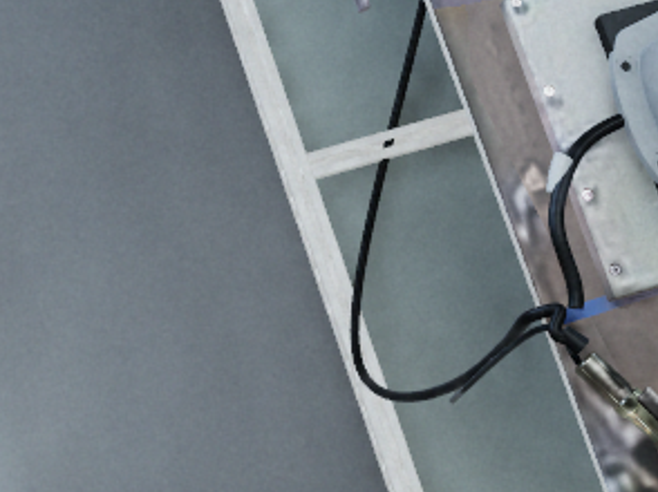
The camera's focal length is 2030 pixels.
> How far away from the viewer does the surface at column 437, row 289 sit (feet)? Return JSON.
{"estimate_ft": 7.5}
> what depth is the surface at column 412, row 443 at
(in feet) Return JSON.
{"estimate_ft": 7.3}
> Calculate the distance from the surface at column 522, row 394 to the surface at column 390, row 370. (in feet) Return JSON.
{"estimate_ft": 0.5}
> What's the distance from my viewpoint to the surface at column 522, row 394 (feet)? Return JSON.
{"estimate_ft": 7.4}
